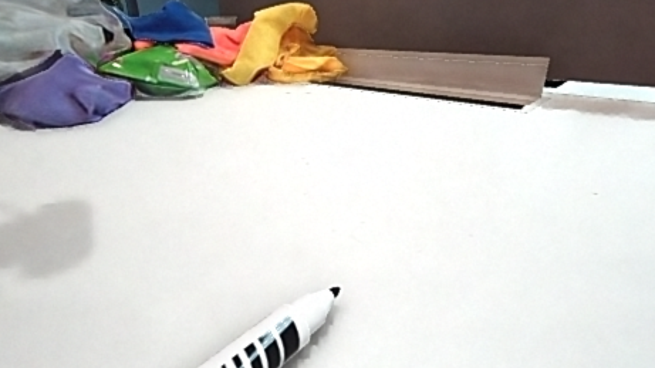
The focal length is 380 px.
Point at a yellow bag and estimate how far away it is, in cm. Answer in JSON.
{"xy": [273, 49], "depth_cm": 67.0}
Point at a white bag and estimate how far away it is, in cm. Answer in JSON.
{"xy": [67, 13], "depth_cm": 50.0}
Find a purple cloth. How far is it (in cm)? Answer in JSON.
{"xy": [80, 94], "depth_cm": 40.7}
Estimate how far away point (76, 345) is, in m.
0.131
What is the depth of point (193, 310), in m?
0.146
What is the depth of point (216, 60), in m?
0.610
